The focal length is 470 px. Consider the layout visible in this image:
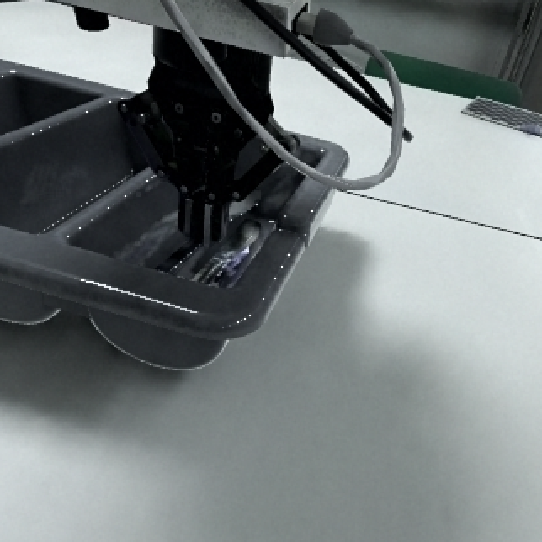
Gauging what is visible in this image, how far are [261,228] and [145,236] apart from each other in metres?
0.163

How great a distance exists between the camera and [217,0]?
8.06 inches

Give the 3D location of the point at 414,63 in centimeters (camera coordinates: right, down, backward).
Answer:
(43.3, -62.2, -138.8)

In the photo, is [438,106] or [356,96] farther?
[438,106]

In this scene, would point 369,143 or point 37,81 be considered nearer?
point 37,81

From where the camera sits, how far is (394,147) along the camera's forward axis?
18.7cm

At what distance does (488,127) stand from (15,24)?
1090 millimetres

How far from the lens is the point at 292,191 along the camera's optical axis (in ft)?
1.709

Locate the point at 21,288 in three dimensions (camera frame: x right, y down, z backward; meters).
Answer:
(-0.170, 0.013, -0.347)

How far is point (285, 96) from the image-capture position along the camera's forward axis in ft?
3.248

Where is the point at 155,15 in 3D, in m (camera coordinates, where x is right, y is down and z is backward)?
(-0.050, -0.112, -0.220)

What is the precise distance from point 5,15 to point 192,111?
116.1 centimetres

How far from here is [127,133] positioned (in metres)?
0.552

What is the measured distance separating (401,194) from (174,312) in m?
0.486

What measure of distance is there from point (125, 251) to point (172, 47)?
155 millimetres

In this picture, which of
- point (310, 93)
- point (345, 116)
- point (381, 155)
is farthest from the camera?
point (310, 93)

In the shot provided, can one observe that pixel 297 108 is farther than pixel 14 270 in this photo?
Yes

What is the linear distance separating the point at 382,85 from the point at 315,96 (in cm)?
27.9

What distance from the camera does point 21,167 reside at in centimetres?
43.1

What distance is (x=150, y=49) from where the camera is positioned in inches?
45.33

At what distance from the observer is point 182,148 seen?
0.337m

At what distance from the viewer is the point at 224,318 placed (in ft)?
0.862

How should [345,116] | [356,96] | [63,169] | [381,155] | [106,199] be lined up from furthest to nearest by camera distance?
[345,116], [381,155], [63,169], [106,199], [356,96]
